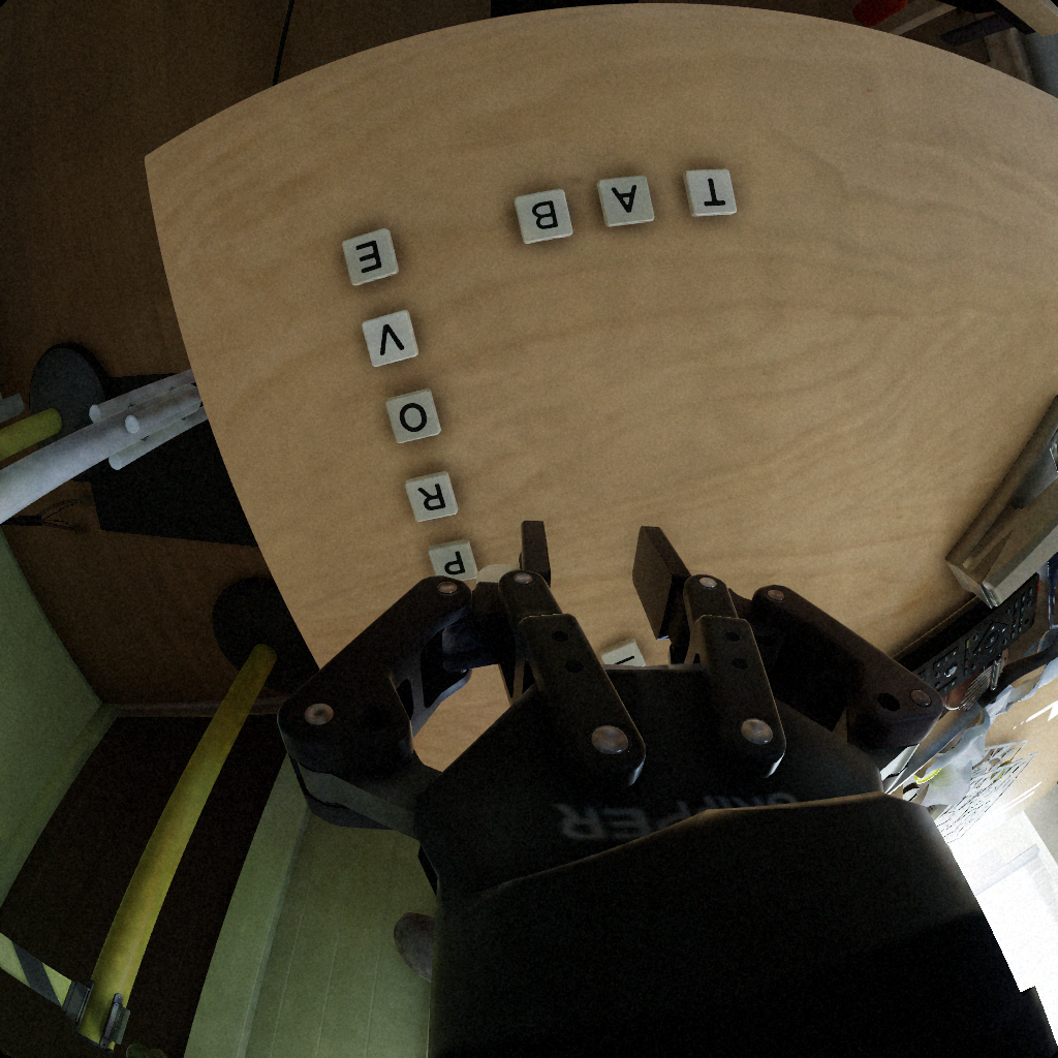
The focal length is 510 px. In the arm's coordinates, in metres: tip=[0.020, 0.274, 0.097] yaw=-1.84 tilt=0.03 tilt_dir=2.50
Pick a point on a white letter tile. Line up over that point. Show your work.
White letter tile: at (396, 327)
Where the gripper would land: (574, 494)
Error right in the image ≈ -0.074 m
Error up in the image ≈ 0.067 m
Image right, in the arm's axes = (cos(yaw), sin(yaw)) = (cos(-1.84), sin(-1.84)) = (-0.266, -0.964)
Image up, in the arm's axes = (-sin(yaw), cos(yaw)) = (0.964, -0.266)
Move = error right * image right + error up * image up = -0.074 * (-0.266, -0.964) + 0.067 * (0.964, -0.266) = (0.084, 0.054) m
Target = tip + move = (0.020, 0.274) + (0.084, 0.054) = (0.104, 0.328) m
Distance to move = sqrt(0.084^2 + 0.054^2) = 0.100 m
Lined up already (within 0.02 m)? 0.100 >= 0.02, so no
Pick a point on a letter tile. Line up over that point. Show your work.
Letter tile: at (632, 194)
Where the gripper would land: (574, 494)
Error right in the image ≈ 0.011 m
Error up in the image ≈ 0.123 m
Image right, in the arm's axes = (cos(yaw), sin(yaw)) = (cos(-1.84), sin(-1.84)) = (-0.266, -0.964)
Image up, in the arm's axes = (-sin(yaw), cos(yaw)) = (0.964, -0.266)
Move = error right * image right + error up * image up = 0.011 * (-0.266, -0.964) + 0.123 * (0.964, -0.266) = (0.116, -0.043) m
Target = tip + move = (0.020, 0.274) + (0.116, -0.043) = (0.136, 0.231) m
Distance to move = sqrt(0.116^2 + (-0.043)^2) = 0.124 m
Lined up already (within 0.02 m)? 0.124 >= 0.02, so no
